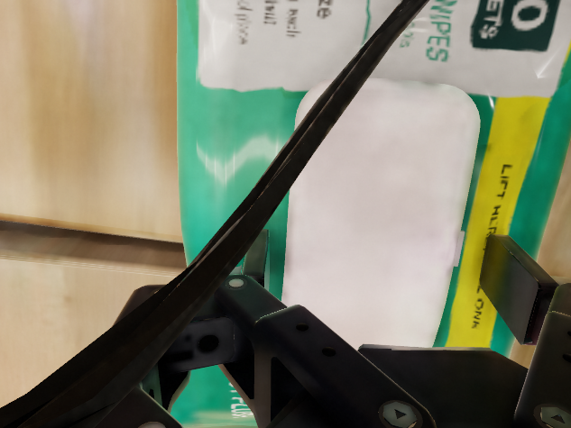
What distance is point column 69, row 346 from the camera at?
About 223 mm.
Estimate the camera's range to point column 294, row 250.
About 159 mm.
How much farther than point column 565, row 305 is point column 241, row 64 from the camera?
About 28 mm.
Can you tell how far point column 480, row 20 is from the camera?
About 133 mm.
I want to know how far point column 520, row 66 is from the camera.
About 138 mm.
